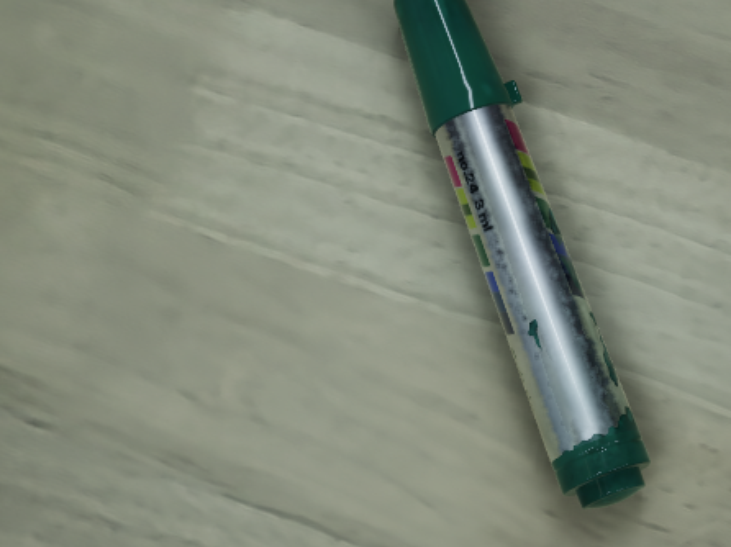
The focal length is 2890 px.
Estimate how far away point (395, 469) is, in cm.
60.7
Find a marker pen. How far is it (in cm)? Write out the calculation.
Location: (543, 295)
Endpoints: (469, 111), (616, 503)
Span in the image = sqrt((616 - 469)^2 + (503 - 111)^2) = 419 px
Real span: about 8.7 cm
Depth = focal length * real span / span in the image = 2890 * 8.7 / 419 = 60.0 cm
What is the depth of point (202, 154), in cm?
62.2
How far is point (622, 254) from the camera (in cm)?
61.5
